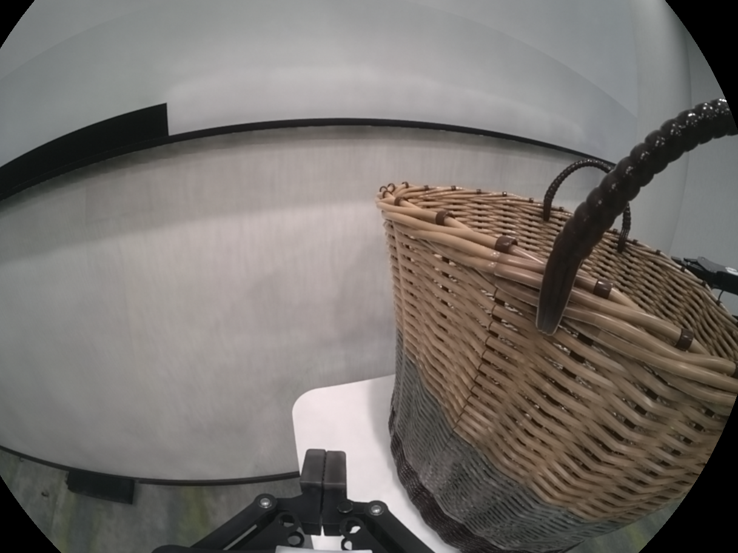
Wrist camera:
1. How should I move — left/right, up/down — so the gripper aims at point (409, 526)?
right by 0.079 m, down by 0.247 m
2. The clothes basket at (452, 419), left or right of the fingertips, and how much?
right by 0.077 m
3. How far from the tips of my gripper is point (226, 109)?
approximately 0.369 m
4. How much left-right adjustment before the fingers are lined up with point (277, 172)?
left by 0.091 m
